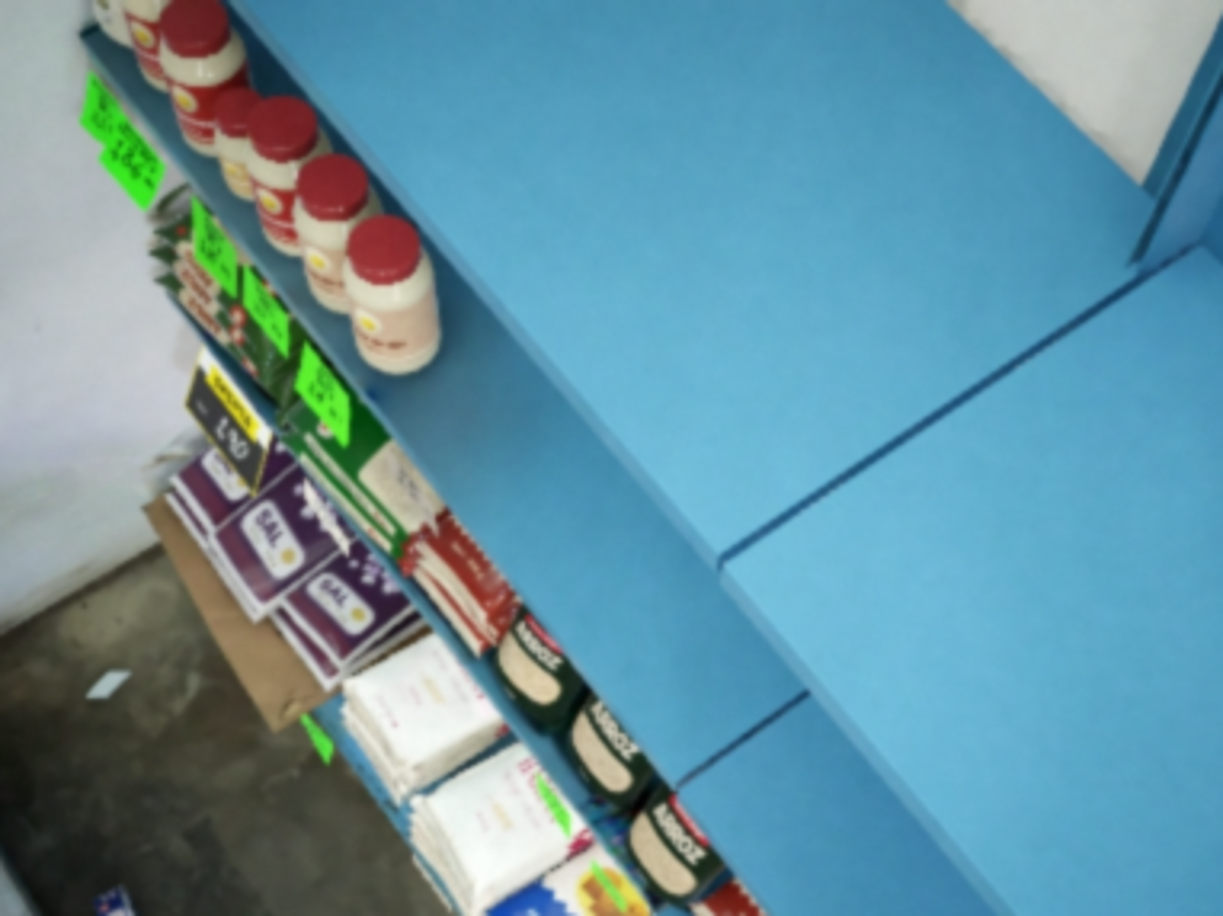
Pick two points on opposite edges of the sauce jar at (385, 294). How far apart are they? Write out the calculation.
Physical size ≈ 7.2 cm
Edge pixels: (349, 302), (435, 285)
Size in pixels = sqrt((435 - 349)^2 + (302 - 285)^2) = 88 px
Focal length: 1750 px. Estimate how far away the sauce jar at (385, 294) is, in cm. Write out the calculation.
Depth = focal length * physical size / size in pixels = 1750 * 7.2 / 88 = 143.2 cm
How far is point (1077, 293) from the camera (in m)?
1.124
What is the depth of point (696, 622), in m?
1.462
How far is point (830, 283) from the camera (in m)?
1.114
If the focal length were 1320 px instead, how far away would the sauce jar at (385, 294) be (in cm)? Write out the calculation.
Depth = focal length * physical size / size in pixels = 1320 * 7.2 / 88 = 108.0 cm
